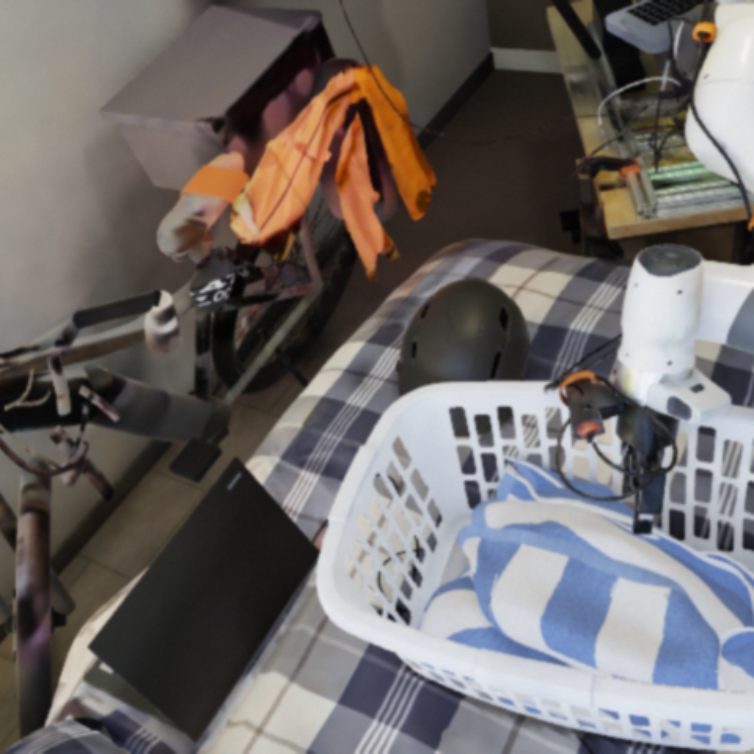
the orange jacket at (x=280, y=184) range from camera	188 cm.
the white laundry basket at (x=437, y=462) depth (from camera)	133 cm.
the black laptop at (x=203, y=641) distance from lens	125 cm.
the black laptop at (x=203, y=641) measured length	36 cm.
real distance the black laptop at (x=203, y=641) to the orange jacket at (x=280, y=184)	100 cm.
